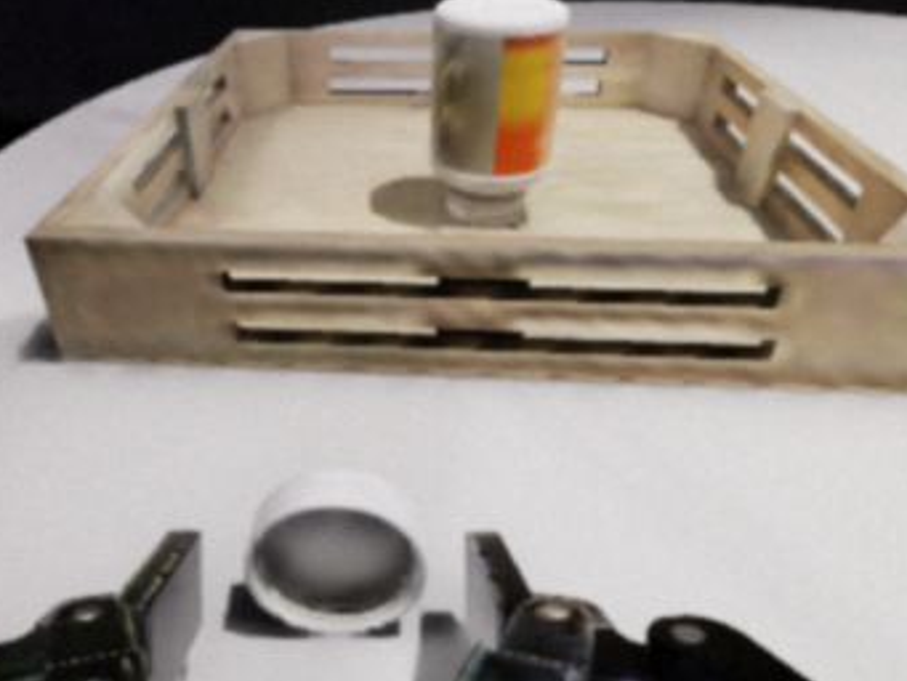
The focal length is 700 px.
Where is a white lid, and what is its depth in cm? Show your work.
Location: (333, 525)
Endpoints: (245, 551), (425, 551)
Size in pixels = 425 − 245 = 180 px
Real size ≈ 3.9 cm
Distance = focal length × real size / size in pixels = 700 × 3.9 / 180 = 15.2 cm
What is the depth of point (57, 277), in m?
0.229
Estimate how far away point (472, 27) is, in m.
0.268
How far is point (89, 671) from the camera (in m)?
0.084
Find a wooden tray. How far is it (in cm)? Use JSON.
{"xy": [304, 224], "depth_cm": 32.8}
